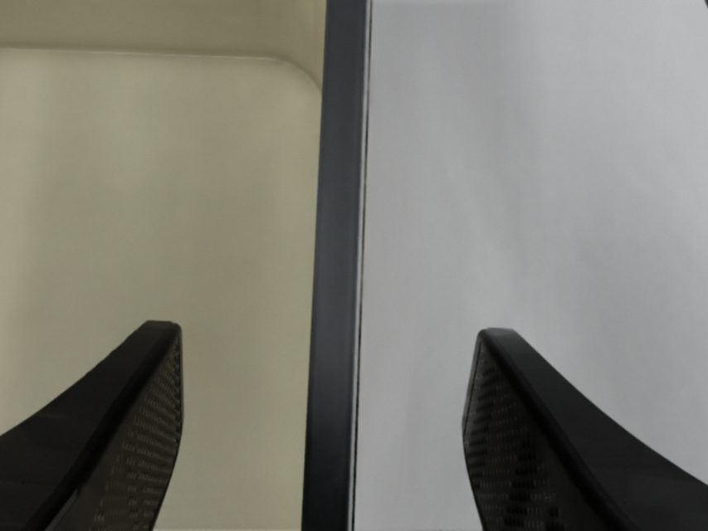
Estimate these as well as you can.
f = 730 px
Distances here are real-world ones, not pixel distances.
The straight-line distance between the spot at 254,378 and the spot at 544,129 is 18 cm.
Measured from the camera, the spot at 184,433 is 31 cm away.
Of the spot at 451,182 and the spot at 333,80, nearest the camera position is the spot at 333,80.
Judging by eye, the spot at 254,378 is 32 cm from the camera.
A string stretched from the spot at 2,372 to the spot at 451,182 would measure 22 cm.
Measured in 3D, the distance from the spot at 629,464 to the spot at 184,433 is 26 cm.
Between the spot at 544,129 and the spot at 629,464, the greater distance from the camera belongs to the spot at 544,129.
